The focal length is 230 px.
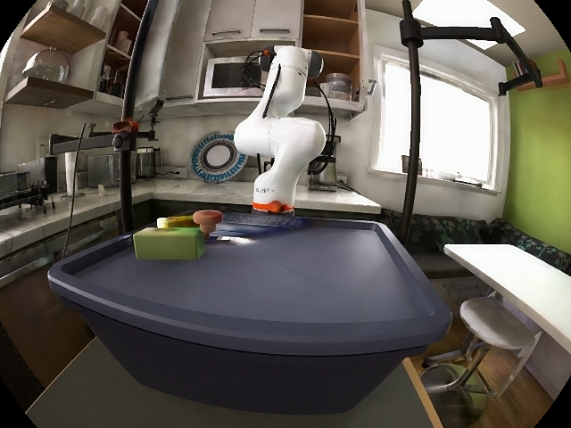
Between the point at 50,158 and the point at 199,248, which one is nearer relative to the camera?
the point at 199,248

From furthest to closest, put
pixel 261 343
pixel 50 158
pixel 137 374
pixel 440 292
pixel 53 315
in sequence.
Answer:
pixel 440 292 > pixel 50 158 > pixel 53 315 > pixel 137 374 > pixel 261 343

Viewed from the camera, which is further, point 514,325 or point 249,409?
point 514,325

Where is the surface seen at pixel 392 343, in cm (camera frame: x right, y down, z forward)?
(8.1, 9.8, 13.9)

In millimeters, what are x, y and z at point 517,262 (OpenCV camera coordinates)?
(1234, 258, 723)

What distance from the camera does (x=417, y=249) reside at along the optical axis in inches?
56.30

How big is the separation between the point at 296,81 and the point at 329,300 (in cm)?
53.8

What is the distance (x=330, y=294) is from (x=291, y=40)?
53.79 inches

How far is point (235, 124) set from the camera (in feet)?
4.995

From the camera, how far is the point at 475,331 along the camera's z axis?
1.831ft

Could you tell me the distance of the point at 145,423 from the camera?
0.163m

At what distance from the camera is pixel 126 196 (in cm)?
39.3

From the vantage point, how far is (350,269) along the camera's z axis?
0.922 ft

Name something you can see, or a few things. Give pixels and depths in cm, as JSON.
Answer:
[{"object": "blue patterned round platter", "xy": [217, 161], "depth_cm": 146.5}, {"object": "stool", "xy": [500, 325], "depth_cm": 56.0}]

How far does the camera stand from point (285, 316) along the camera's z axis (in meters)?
0.184

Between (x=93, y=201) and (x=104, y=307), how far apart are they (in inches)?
33.06

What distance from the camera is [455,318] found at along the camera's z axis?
136.8 cm

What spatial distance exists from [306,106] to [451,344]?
6.288ft
